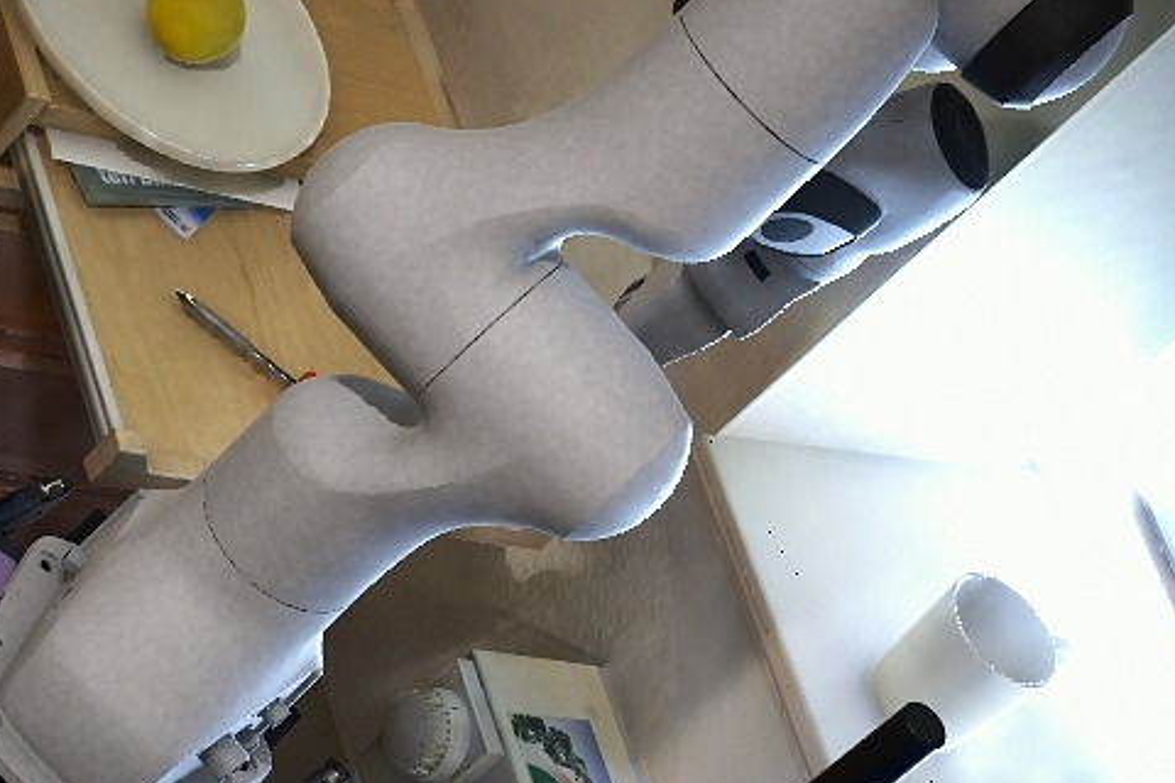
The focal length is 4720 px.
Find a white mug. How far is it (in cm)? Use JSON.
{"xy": [958, 669], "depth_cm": 317.7}
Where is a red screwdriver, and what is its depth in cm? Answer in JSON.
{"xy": [268, 363], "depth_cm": 315.5}
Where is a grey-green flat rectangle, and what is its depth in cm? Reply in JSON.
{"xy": [104, 194], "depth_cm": 317.0}
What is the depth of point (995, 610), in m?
3.247
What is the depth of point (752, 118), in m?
2.402
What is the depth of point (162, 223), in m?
3.202
